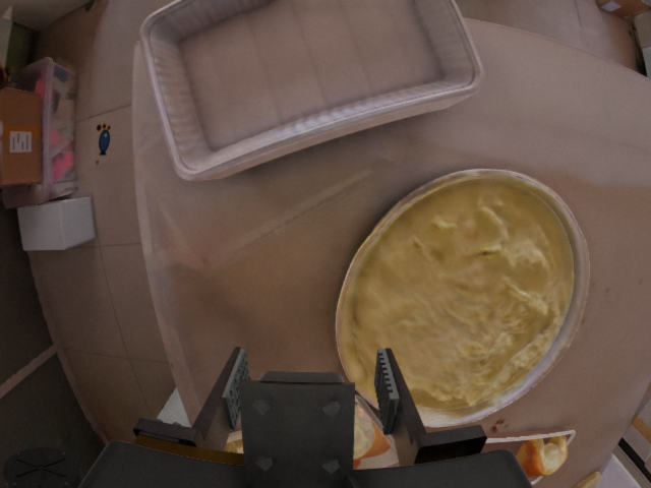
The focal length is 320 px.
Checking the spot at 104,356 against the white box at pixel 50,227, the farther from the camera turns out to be the spot at 104,356.
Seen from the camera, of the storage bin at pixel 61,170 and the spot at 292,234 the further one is the storage bin at pixel 61,170.
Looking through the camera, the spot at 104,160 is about one thousand one hundred twenty-one millimetres away.
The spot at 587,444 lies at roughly three hundred sixty millimetres from the camera.
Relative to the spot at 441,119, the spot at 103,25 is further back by seven hundred twenty millimetres.
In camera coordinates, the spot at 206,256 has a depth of two hundred seventy-eight millimetres.
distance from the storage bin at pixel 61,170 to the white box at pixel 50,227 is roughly two hundred seventy-one millimetres
